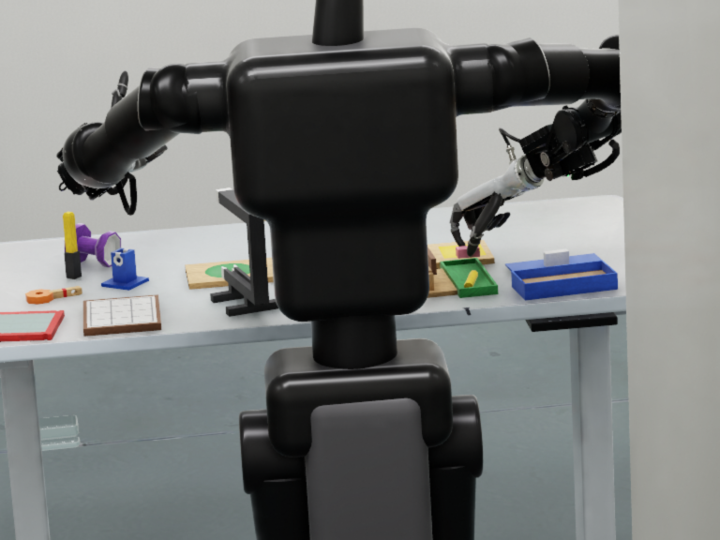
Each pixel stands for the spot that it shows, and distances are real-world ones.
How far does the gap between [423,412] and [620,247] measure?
713 mm

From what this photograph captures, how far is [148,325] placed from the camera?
4.305 m

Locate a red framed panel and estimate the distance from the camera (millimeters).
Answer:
(29, 325), 4335 millimeters

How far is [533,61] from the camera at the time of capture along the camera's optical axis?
3.962 m

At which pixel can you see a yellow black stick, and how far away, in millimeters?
[70,264], 4588 millimeters

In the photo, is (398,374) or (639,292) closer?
(639,292)

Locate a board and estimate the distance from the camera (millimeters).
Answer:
(112, 310), 4379 millimeters

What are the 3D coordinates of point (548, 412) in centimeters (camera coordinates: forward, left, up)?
(585.9, -39.7, -30.0)

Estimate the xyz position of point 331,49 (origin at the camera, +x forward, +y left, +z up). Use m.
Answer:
(3.912, 0.040, 0.310)

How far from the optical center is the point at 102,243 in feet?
15.190

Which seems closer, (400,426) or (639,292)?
(639,292)

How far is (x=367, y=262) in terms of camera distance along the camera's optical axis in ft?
13.049

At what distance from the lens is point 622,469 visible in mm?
5524

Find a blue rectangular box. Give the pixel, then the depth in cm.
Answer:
(563,284), 436.3 cm

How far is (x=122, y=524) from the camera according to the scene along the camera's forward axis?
538.3cm

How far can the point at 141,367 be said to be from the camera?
628.5 centimetres

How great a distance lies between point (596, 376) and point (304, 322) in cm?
61.5

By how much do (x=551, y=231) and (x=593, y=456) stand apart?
38.7 centimetres

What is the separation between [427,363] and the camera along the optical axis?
4.044 metres

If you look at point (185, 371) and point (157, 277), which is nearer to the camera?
point (157, 277)

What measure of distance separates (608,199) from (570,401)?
1101mm
